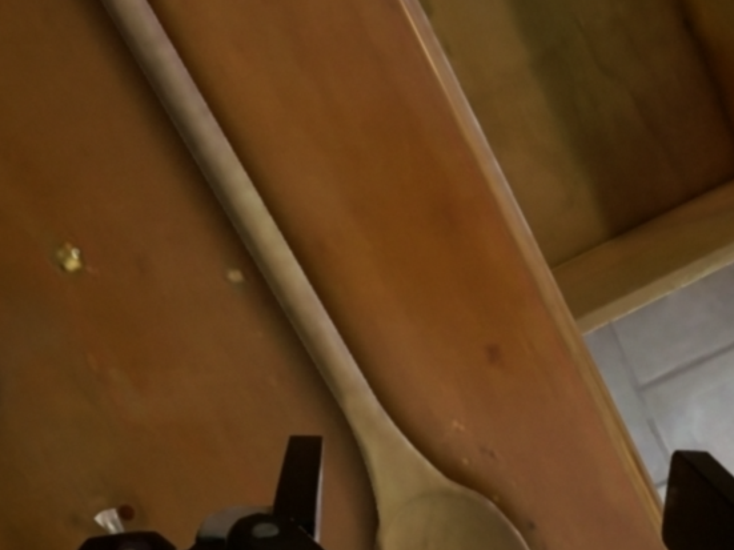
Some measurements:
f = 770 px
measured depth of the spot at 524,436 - 29.3 centimeters
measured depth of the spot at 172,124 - 27.5 centimeters
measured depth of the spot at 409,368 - 28.9 centimeters
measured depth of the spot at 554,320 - 28.6 centimeters
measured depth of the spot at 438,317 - 28.6 centimeters
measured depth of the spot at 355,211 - 28.0 centimeters
